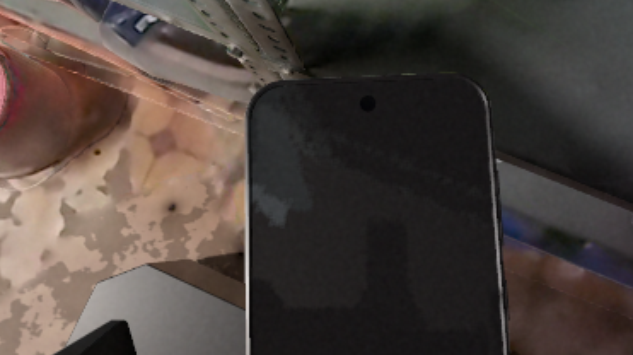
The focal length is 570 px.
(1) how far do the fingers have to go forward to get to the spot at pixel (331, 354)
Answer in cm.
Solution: About 3.6 cm, forward only.
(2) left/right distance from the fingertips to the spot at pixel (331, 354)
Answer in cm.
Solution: Best guess: 1.5 cm to the left.
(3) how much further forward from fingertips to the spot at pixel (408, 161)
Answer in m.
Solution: Estimated 0.066 m.
